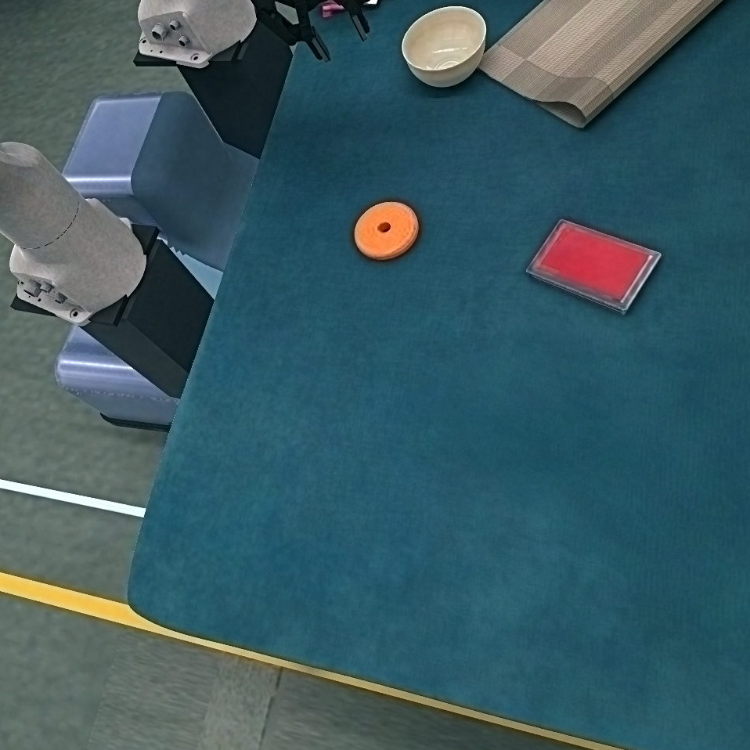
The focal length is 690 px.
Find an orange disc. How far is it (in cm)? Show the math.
Pixel: (369, 235)
Opposite edges: (357, 245), (415, 216)
Apparent size = √((415 - 357)² + (245 - 216)²) = 65 px
True size ≈ 8.7 cm
Depth = focal length × true size / apparent size = 690 × 8.7 / 65 = 92.4 cm
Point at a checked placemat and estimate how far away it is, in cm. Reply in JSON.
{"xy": [631, 19], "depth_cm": 94.7}
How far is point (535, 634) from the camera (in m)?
0.707
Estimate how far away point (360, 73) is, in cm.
107.0
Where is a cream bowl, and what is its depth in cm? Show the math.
Pixel: (436, 56)
Opposite edges: (401, 46), (484, 46)
Apparent size = 484 - 401 = 83 px
True size ≈ 11.9 cm
Depth = focal length × true size / apparent size = 690 × 11.9 / 83 = 98.9 cm
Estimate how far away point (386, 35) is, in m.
1.085
